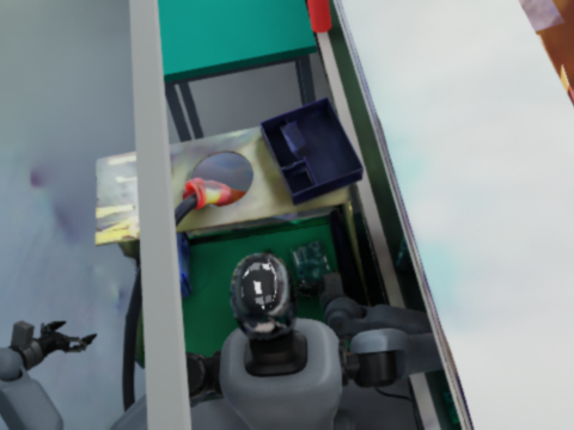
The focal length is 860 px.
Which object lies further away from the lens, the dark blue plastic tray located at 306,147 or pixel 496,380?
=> The dark blue plastic tray located at 306,147.
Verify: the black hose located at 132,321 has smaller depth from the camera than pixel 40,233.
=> Yes.
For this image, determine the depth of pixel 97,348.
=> 3.52 metres.
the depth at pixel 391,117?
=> 2.18 metres.
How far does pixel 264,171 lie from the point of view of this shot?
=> 2.23 metres.
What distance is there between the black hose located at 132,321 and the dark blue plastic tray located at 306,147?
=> 0.63 metres.
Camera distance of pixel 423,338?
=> 1.98 metres.
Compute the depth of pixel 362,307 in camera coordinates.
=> 2.20 metres.
